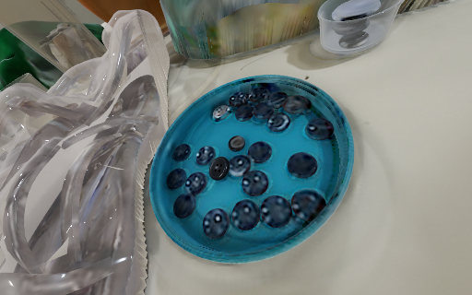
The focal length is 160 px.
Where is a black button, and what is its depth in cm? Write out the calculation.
Pixel: (278, 209)
Edges: (276, 195), (276, 227)
Size in the image = 227 - 195 = 32 px
Real size: about 1.3 cm
Distance = focal length * real size / size in the image = 160 * 1.3 / 32 = 6.5 cm
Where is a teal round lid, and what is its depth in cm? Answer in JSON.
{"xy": [206, 129], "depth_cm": 11.6}
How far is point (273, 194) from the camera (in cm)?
7.6
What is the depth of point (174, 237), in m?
0.067
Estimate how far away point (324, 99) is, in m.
0.082
